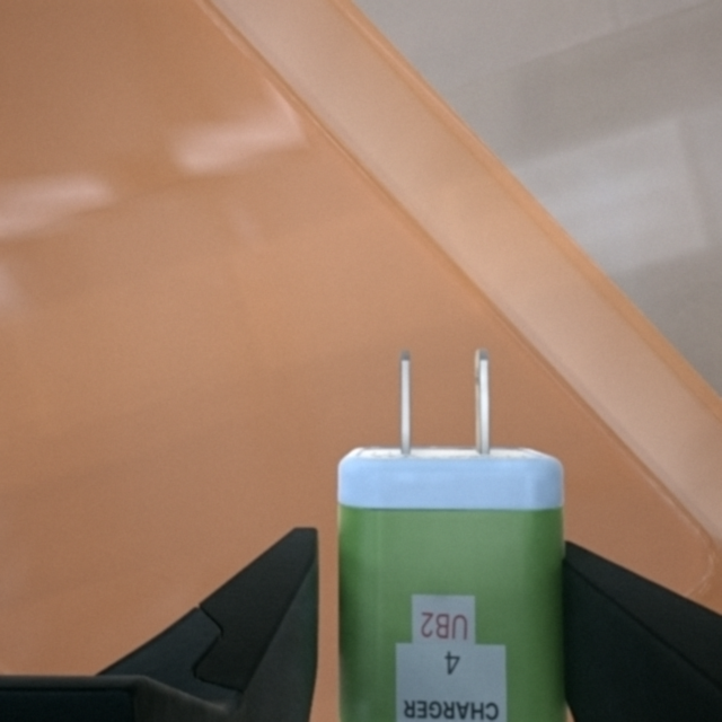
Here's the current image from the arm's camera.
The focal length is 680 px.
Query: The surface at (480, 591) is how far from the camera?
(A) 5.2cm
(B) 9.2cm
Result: B
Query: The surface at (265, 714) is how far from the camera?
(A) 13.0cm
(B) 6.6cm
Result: B
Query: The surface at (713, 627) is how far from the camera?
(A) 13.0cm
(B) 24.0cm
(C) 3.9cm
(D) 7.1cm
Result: D
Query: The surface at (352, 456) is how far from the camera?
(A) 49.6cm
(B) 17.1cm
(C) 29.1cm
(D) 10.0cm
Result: D
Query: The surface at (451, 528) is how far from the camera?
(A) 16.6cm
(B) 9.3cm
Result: B
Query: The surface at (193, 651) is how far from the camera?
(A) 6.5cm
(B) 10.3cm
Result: A
